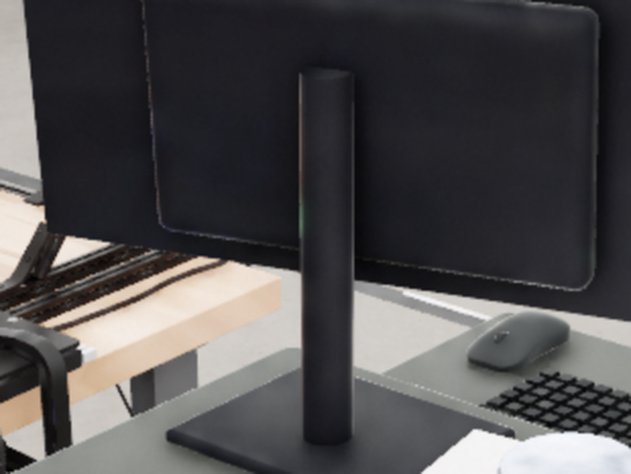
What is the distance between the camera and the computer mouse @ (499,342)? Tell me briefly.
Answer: The distance from the camera to the computer mouse @ (499,342) is 198 cm.
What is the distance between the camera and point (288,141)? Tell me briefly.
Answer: The distance from the camera to point (288,141) is 160 cm.
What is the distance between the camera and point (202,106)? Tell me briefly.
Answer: The distance from the camera to point (202,106) is 162 cm.
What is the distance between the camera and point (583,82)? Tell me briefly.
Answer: The distance from the camera to point (583,82) is 147 cm.
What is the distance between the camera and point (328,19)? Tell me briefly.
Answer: The distance from the camera to point (328,19) is 154 cm.
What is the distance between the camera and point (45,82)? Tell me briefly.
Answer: The distance from the camera to point (45,82) is 170 cm.
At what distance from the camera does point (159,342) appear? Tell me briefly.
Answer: The distance between the lens and point (159,342) is 224 cm.
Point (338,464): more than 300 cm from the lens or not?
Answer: no
